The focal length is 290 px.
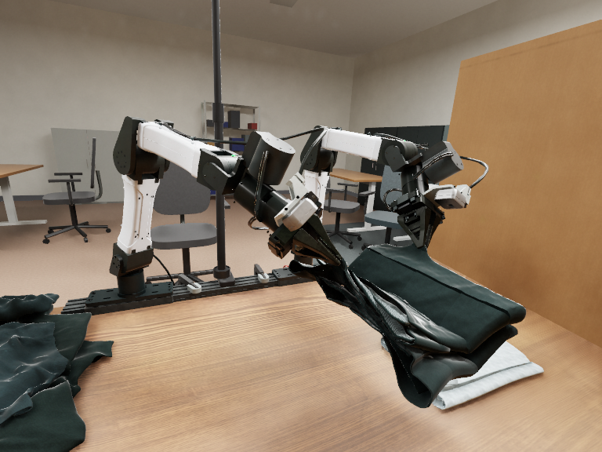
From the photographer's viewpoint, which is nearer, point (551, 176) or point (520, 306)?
point (520, 306)

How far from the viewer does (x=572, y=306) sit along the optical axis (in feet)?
2.498

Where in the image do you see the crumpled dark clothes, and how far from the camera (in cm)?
(61, 431), 42.8 cm

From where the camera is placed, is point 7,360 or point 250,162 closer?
point 250,162

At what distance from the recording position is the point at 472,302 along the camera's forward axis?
0.445m

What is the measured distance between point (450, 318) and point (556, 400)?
33.2 cm

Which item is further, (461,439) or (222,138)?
(222,138)

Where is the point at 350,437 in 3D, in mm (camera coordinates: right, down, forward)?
(78, 331, 461)

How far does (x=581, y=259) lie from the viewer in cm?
74.0

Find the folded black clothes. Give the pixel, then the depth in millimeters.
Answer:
(458, 333), 426 millimeters

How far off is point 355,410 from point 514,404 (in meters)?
0.298

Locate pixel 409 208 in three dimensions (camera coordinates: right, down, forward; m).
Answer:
(0.218, -0.035, 0.590)

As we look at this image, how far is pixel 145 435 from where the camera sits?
1.467 feet

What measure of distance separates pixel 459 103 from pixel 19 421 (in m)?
1.390

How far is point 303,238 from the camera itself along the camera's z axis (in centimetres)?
43.5

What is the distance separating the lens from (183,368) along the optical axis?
581mm

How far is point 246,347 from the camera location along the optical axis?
0.649 metres

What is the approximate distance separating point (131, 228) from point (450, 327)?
2.236 ft

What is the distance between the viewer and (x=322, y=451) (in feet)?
1.435
